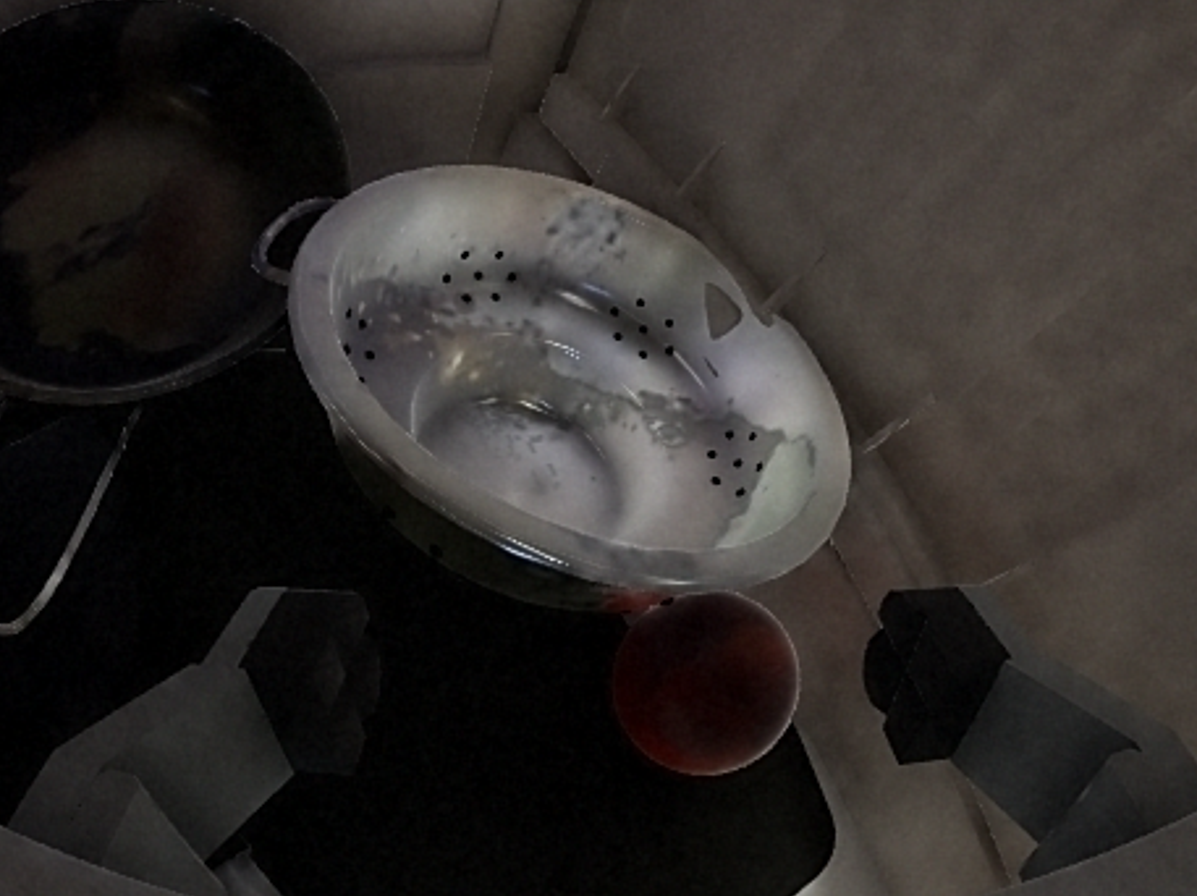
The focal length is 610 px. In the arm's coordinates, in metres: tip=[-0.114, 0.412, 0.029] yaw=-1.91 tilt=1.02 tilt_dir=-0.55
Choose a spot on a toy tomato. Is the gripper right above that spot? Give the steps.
Toy tomato: at (687, 700)
Spot straight below the gripper: (528, 698)
Error right in the image ≈ 0.020 m
Error up in the image ≈ -0.005 m
Image right, in the arm's axes = (cos(yaw), sin(yaw)) = (cos(-1.91), sin(-1.91)) = (-0.333, -0.943)
Image up, in the arm's axes = (-sin(yaw), cos(yaw)) = (0.943, -0.333)
Move = error right × image right + error up × image up = 0.020 × (-0.333, -0.943) + (-0.005) × (0.943, -0.333) = (-0.011, -0.017) m
Goal = tip + move = (-0.114, 0.412) + (-0.011, -0.017) = (-0.125, 0.395) m
Length of the move = √((-0.011)² + (-0.017)²) = 0.02025 m
Lined up (within 0.02 m)? 0.02025 ≥ 0.02, so no
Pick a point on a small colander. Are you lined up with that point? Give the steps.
Small colander: at (546, 347)
Spot straight below the gripper: (528, 698)
Error right in the image ≈ -0.005 m, after correcting for the viewing angle (in raw pixels, the point is right of the landing spot)
Error up in the image ≈ 0.075 m
Image right, in the arm's axes = (cos(yaw), sin(yaw)) = (cos(-1.91), sin(-1.91)) = (-0.333, -0.943)
Image up, in the arm's axes = (-sin(yaw), cos(yaw)) = (0.943, -0.333)
Move = error right × image right + error up × image up = -0.005 × (-0.333, -0.943) + 0.075 × (0.943, -0.333) = (0.072, -0.020) m
Goal = tip + move = (-0.114, 0.412) + (0.072, -0.020) = (-0.042, 0.392) m
Length of the move = √(0.072² + (-0.020)²) = 0.075 m
Lined up (within 0.02 m)? 0.075 ≥ 0.02, so no
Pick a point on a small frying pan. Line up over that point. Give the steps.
Small frying pan: at (113, 119)
Spot straight below the gripper: (528, 698)
Error right in the image ≈ -0.112 m
Error up in the image ≈ 0.090 m
Image right, in the arm's axes = (cos(yaw), sin(yaw)) = (cos(-1.91), sin(-1.91)) = (-0.333, -0.943)
Image up, in the arm's axes = (-sin(yaw), cos(yaw)) = (0.943, -0.333)
Move = error right × image right + error up × image up = -0.112 × (-0.333, -0.943) + 0.090 × (0.943, -0.333) = (0.122, 0.076) m
Goal = tip + move = (-0.114, 0.412) + (0.122, 0.076) = (0.008, 0.488) m
Length of the move = √(0.122² + 0.076²) = 0.144 m
Lined up to begin with (within 0.02 m)? 0.144 ≥ 0.02, so no
